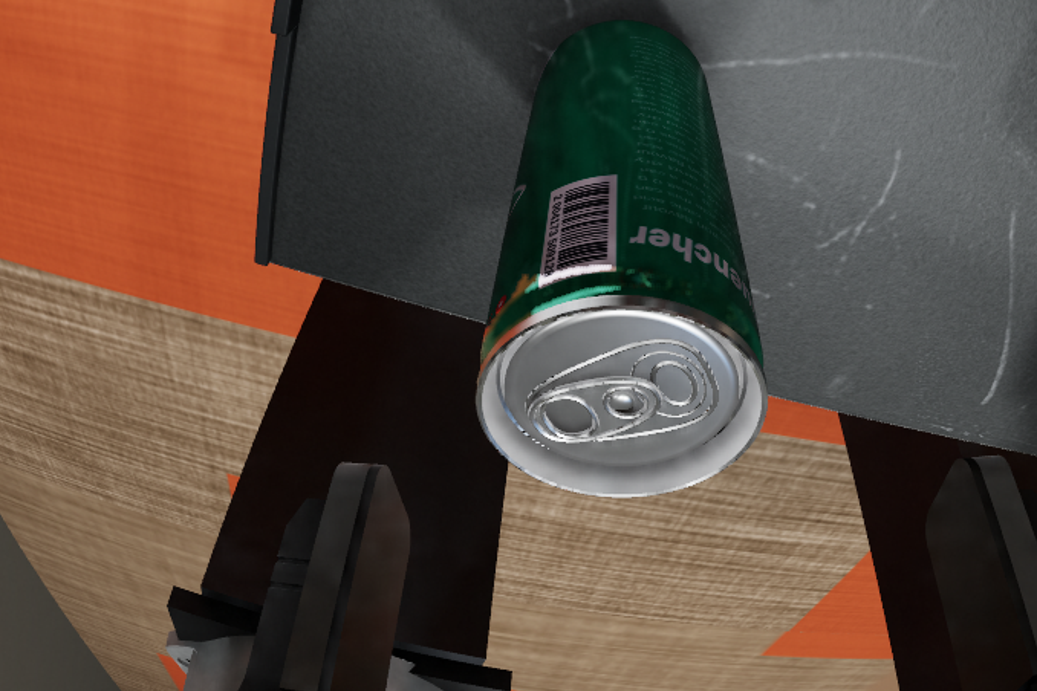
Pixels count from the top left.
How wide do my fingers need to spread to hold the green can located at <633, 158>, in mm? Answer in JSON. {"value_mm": 48}
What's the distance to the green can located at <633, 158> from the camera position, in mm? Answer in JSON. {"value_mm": 152}
